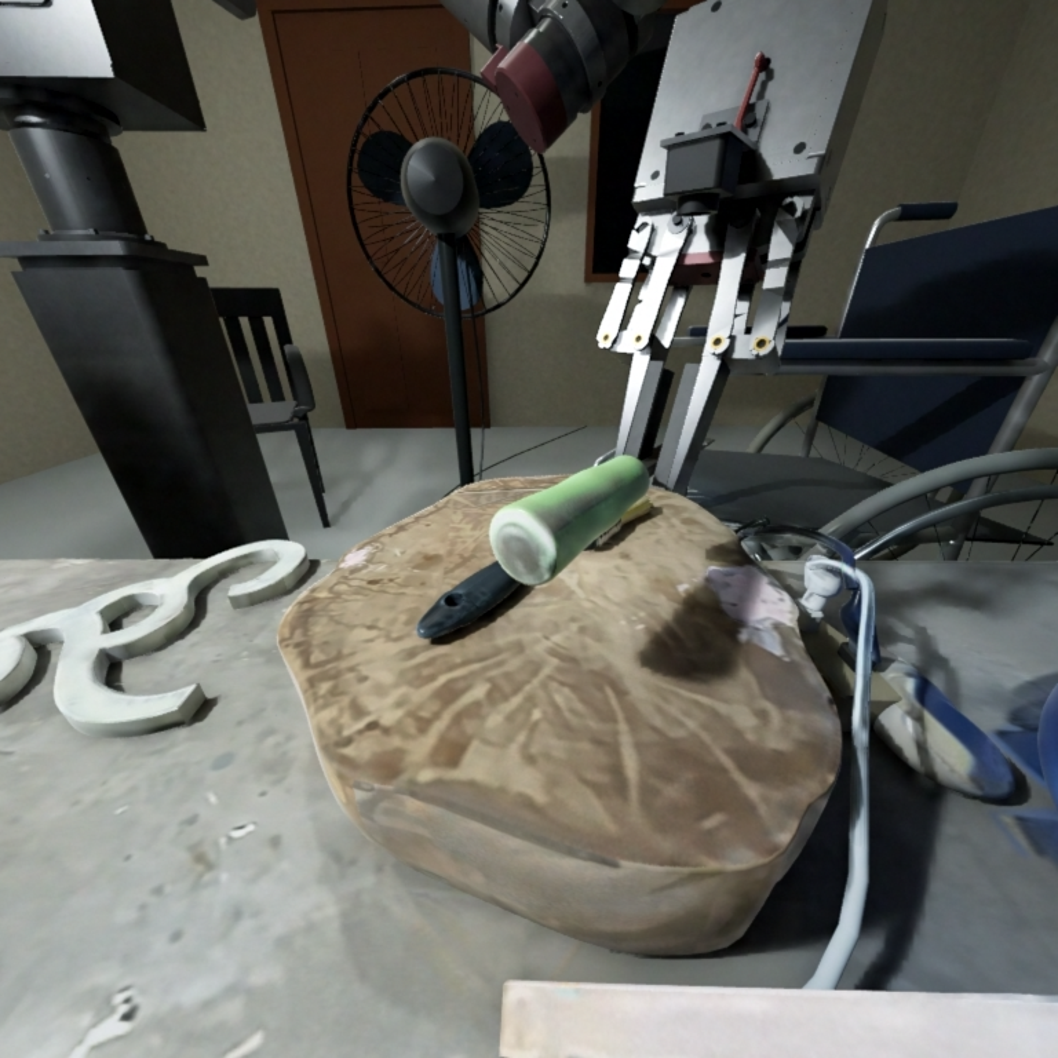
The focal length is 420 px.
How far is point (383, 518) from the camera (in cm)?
172.9
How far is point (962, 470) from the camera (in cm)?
52.7
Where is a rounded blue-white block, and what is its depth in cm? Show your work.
Location: (978, 768)
Edges: (907, 763), (955, 708)
Size in pixels = sqrt((955 - 907)^2 + (763 - 708)^2) = 73 px
Physical size: about 3.7 cm
Depth = focal length * physical size / size in pixels = 420 * 3.7 / 73 = 21.3 cm
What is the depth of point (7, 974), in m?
0.154
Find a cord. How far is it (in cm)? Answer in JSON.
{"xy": [853, 583], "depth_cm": 23.1}
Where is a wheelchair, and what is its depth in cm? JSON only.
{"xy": [926, 380], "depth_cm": 71.3}
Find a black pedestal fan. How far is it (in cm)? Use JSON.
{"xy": [411, 178], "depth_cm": 68.1}
